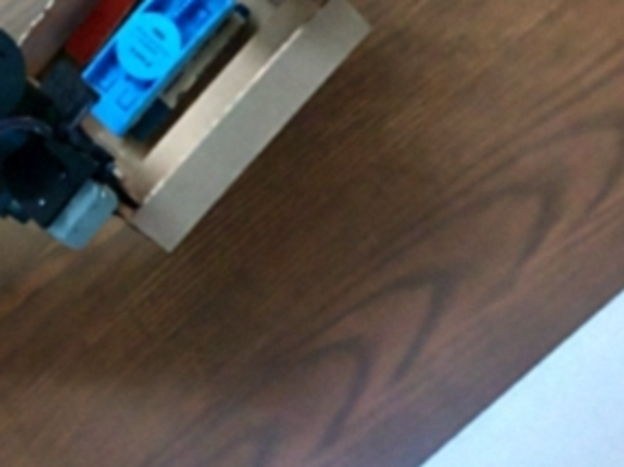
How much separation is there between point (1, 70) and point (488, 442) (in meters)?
0.492

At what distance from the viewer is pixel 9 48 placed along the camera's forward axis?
61.8 cm

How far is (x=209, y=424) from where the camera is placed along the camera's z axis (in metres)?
0.977

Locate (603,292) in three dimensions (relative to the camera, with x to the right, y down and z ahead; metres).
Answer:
(0.239, 0.049, 0.981)

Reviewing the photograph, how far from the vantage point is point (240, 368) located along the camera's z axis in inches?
38.42

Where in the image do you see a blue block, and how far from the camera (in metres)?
(129,53), 0.902 metres

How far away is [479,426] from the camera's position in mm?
958

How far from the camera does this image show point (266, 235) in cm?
97.1

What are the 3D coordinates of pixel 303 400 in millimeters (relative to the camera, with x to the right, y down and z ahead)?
(-8, 142, 978)

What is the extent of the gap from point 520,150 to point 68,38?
1.279ft

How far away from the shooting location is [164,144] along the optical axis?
85.4cm

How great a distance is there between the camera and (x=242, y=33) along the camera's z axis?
95.8cm

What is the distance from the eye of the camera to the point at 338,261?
38.34 inches

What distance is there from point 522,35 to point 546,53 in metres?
0.024

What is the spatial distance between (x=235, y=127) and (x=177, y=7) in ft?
0.750
